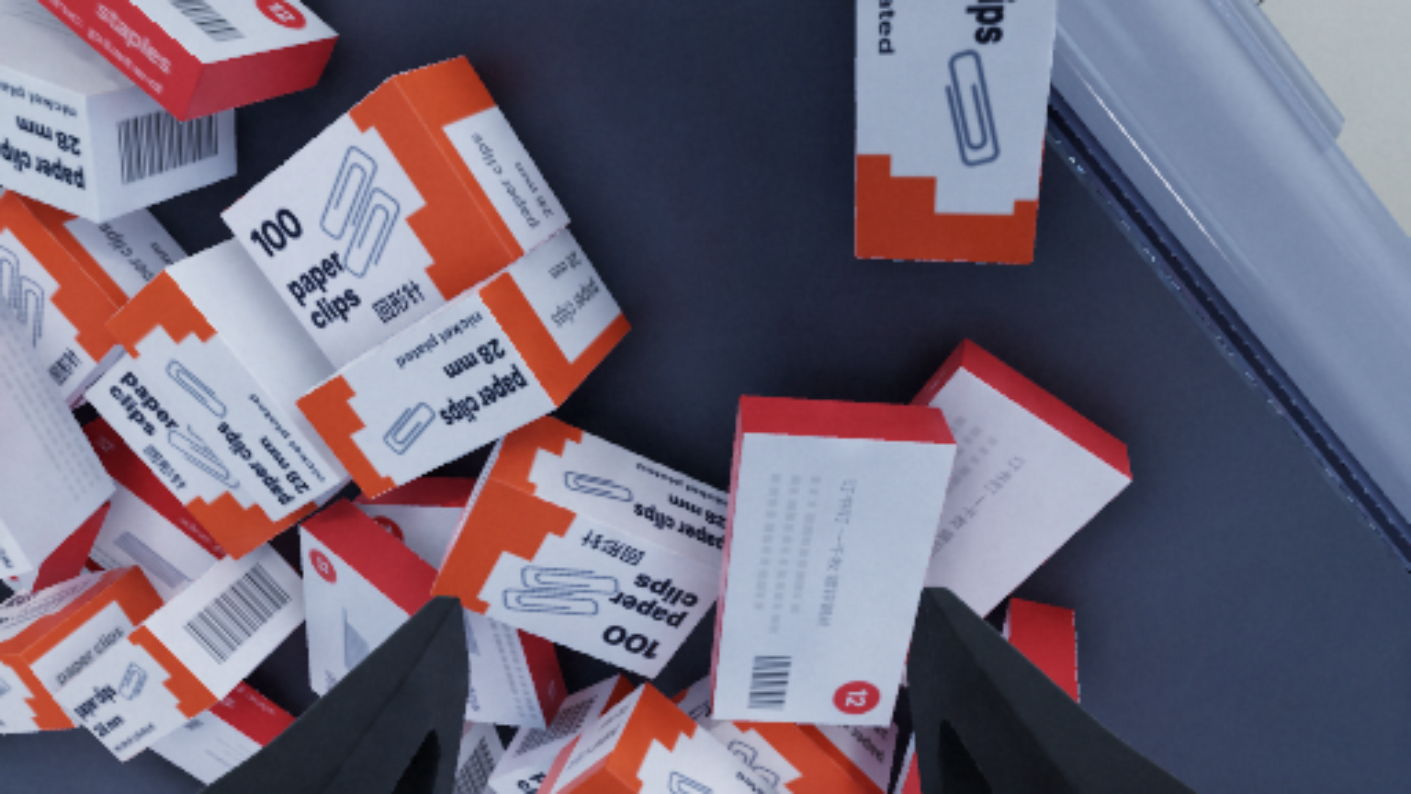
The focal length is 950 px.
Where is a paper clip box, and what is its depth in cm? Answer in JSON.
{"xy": [197, 668], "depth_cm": 21.4}
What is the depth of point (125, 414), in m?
0.218
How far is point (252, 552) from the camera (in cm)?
23.7
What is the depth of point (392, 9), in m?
0.180
